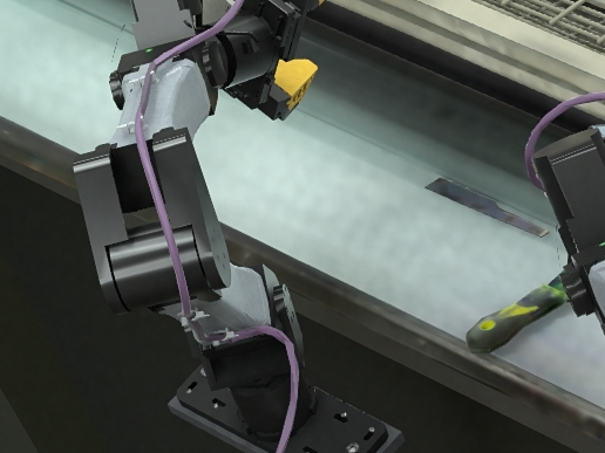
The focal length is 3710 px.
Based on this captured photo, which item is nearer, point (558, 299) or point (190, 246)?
point (190, 246)

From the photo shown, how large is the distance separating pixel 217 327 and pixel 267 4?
0.317 metres

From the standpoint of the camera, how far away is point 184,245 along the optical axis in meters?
2.812

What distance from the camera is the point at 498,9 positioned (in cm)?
331.1

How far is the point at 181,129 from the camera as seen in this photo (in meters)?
2.831

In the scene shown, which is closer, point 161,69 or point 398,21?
point 161,69

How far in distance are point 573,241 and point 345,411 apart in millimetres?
390

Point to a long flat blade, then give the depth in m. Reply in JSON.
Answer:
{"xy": [478, 200], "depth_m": 3.385}

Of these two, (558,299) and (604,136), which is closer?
(604,136)

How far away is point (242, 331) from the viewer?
3017 millimetres

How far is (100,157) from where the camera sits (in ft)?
9.285

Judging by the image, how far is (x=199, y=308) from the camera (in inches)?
114.52

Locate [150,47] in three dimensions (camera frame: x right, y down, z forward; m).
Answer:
(-0.125, -0.147, 3.047)

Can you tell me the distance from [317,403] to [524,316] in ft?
0.650

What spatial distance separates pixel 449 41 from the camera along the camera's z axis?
3236mm

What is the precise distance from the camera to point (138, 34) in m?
3.078

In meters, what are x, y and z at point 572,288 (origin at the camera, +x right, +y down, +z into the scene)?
(0.200, 0.046, 2.746)

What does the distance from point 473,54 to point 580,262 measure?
1.729ft
